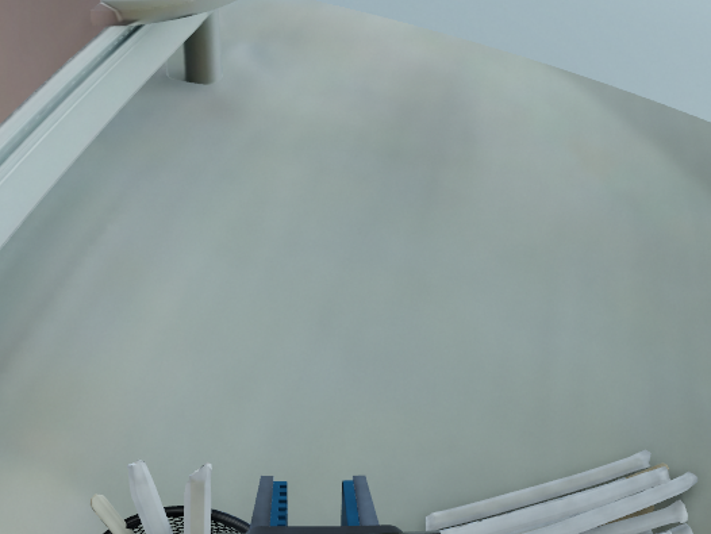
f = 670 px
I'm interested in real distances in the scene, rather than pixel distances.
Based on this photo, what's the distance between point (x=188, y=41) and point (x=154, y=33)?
118 millimeters
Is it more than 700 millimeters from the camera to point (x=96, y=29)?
nope
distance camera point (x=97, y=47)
415 millimeters
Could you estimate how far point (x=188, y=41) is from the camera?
590 millimeters
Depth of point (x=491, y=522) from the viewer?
339 millimeters
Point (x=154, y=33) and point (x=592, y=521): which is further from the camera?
point (x=154, y=33)
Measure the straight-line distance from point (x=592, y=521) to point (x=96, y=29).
452 millimeters
